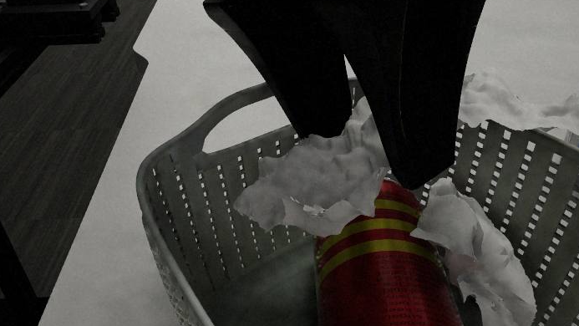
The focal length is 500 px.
Which is closer to the camera if you compare the surface at [63, 134] and the surface at [147, 210]? Reply in plain English. That's the surface at [147, 210].
What's the camera depth reading for the surface at [78, 241] (centimeters)? Reply in plain English. The camera is 29.6 cm from the surface at [78, 241].
How far apart are the surface at [576, 200] and the surface at [147, 210] in real space, point to point (centimeters)? Reply in plain English. Around 16.5 cm, point to point.
The surface at [576, 200] and the surface at [64, 33]: how much farther off is the second one (centimeters)? Reply in plain English. My estimate is 37.5 cm.
